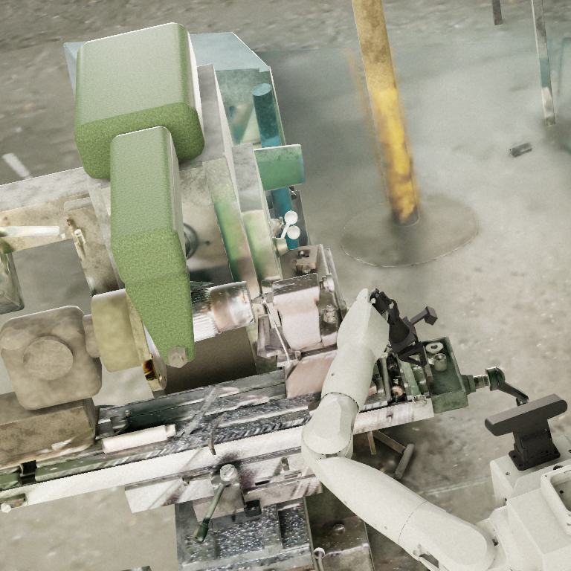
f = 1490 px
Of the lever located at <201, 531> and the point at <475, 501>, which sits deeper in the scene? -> The point at <475, 501>.
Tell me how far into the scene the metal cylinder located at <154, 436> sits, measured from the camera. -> 378 cm.
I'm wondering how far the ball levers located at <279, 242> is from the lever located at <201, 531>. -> 84 cm.
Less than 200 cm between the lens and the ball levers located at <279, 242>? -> No.
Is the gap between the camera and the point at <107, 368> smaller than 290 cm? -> No.
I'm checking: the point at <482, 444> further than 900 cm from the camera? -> No.
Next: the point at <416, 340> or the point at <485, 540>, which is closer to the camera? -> The point at <485, 540>.
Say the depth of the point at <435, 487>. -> 494 cm.
